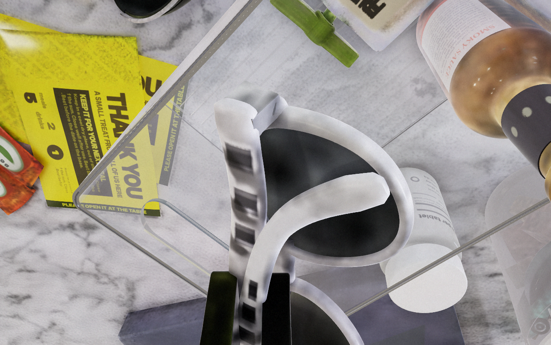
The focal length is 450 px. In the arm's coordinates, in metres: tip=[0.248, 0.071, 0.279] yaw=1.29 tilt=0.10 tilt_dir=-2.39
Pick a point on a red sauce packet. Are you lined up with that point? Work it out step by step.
Red sauce packet: pixel (32, 168)
Where the gripper would land: (291, 52)
Offset right in the image ~ -0.205 m
Offset up in the image ~ -0.101 m
Image right, in the arm's axes = (cos(yaw), sin(yaw)) = (cos(1.29), sin(1.29)) = (0.277, 0.961)
Image up, in the arm's axes = (-sin(yaw), cos(yaw)) = (-0.961, 0.277)
Move = offset right * image right + offset up * image up = -0.205 * (0.277, 0.961) + (-0.101) * (-0.961, 0.277) = (0.040, -0.225) m
New position = tip + move = (0.248, 0.071) + (0.040, -0.225) = (0.288, -0.154) m
Length of the move = sqrt(0.040**2 + (-0.225)**2) = 0.229 m
Lined up (within 0.02 m)? 0.229 >= 0.02, so no
